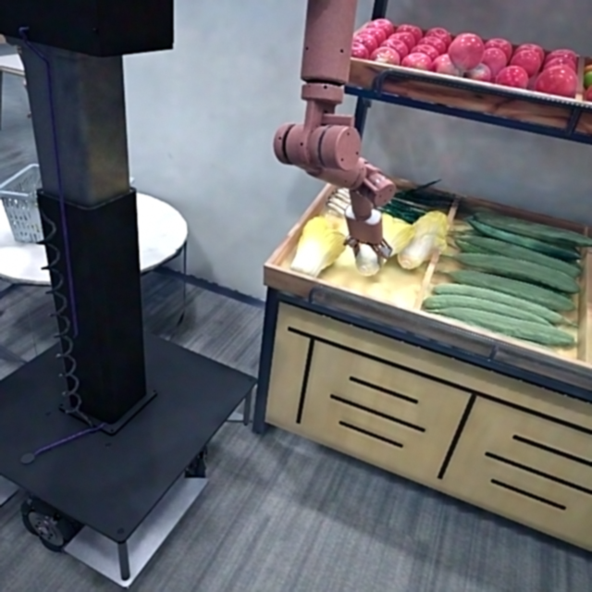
(1) 2 metres: is the green cucumber at 514,268 farther than that from the camera?
Solution: No
(2) distance the long green vegetable at 474,225 and the cabbage at 431,224
Give it in meters.
Solution: 0.18
(3) Figure out whether point 262,426 or the cabbage at 431,224 is nearer the camera.
Solution: cabbage at 431,224
(4) What's the z-distance of point 206,390 from the camera? Give it in meters.
Solution: 1.40
(5) Give me the depth of the long green vegetable at 474,225. Give it in meters.
Solution: 1.52
(6) Compare the depth of point 249,317 and point 302,262. Which is farther?
Solution: point 249,317
(7) From this vantage point, how far off is point 171,228? Give it in meters.
Solution: 2.04
